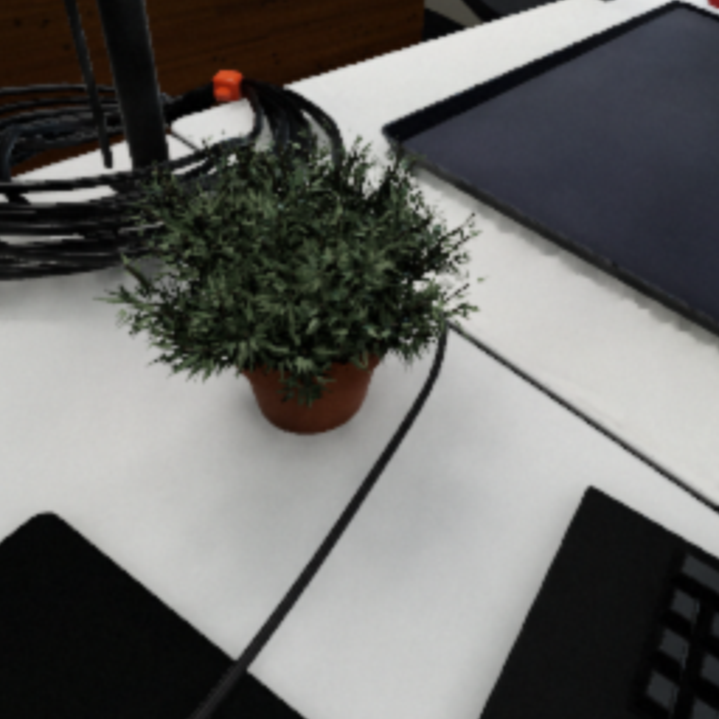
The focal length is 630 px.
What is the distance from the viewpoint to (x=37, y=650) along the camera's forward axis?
326 mm

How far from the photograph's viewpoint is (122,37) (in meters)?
0.41

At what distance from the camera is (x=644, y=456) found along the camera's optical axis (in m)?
0.38

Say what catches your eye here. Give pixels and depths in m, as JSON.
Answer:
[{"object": "potted plant", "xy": [338, 265], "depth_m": 0.281}, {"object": "dark grey tray", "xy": [644, 169], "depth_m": 0.583}]

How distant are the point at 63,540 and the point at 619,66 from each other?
2.592ft

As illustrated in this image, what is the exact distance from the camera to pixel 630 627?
30.1cm

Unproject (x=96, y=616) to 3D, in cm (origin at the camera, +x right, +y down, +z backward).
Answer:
(-9.7, 9.7, -33.2)

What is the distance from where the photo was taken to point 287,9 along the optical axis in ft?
4.98

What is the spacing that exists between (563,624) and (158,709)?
167 millimetres

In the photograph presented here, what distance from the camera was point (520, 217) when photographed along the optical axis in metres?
0.51

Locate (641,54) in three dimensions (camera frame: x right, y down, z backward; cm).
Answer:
(41.7, -45.3, -77.9)

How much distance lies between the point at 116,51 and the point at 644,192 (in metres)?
0.46

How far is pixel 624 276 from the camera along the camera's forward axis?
46.4 centimetres

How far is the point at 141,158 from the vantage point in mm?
480
